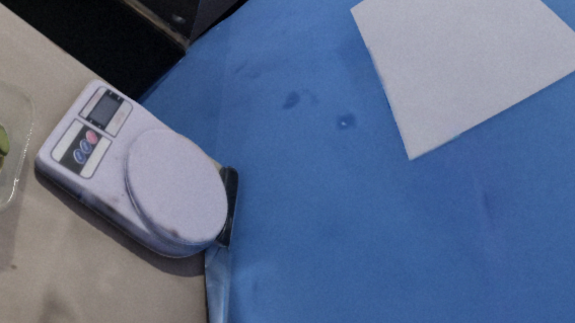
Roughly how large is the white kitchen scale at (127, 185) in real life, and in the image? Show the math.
True size ≈ 22.0 cm
Edge pixels: (61, 119), (221, 231)
Size in the image = √((221 − 61)² + (231 − 119)²) = 195 px
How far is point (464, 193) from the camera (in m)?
0.303
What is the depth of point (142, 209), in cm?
39.7
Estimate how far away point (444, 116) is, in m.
0.357
